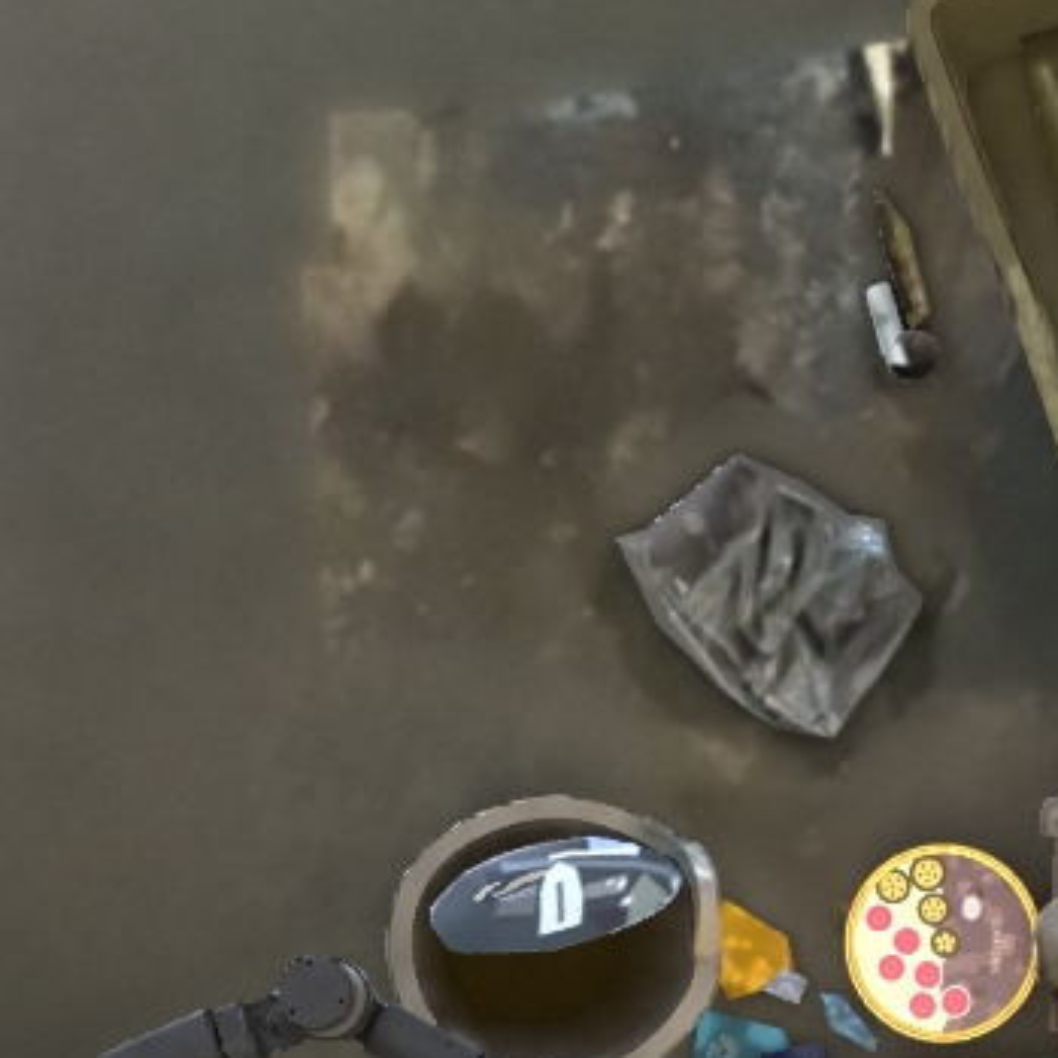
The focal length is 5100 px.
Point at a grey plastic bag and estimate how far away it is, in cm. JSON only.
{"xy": [756, 626], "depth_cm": 449.0}
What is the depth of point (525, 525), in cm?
453.6
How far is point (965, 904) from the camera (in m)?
4.314
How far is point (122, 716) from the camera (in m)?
4.511
